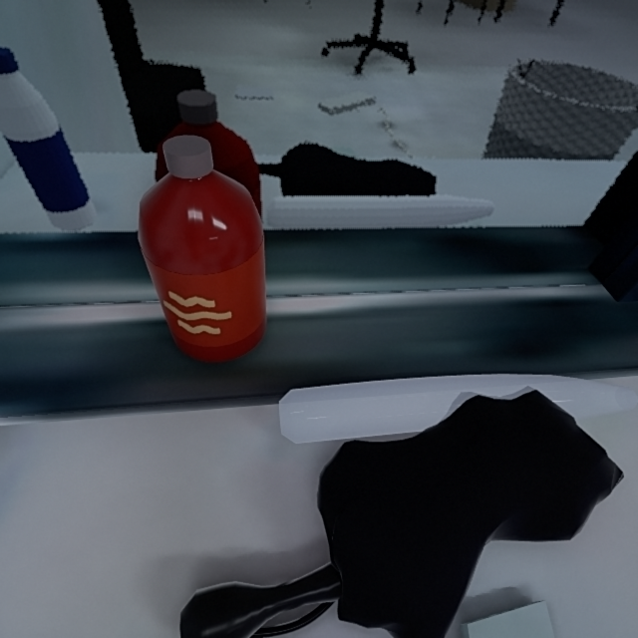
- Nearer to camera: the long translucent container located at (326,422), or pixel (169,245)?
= pixel (169,245)
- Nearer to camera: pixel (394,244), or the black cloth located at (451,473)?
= black cloth located at (451,473)
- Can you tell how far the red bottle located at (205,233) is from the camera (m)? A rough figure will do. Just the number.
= 0.27
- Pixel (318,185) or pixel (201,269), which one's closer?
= pixel (201,269)
